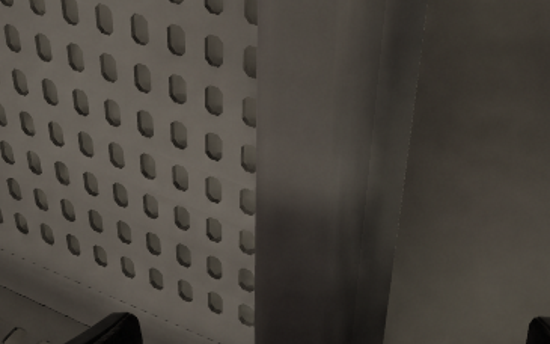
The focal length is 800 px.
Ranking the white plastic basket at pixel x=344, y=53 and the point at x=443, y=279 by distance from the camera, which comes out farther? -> point at x=443, y=279
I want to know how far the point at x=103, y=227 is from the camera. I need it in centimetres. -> 26.2
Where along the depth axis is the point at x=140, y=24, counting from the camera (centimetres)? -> 21.4
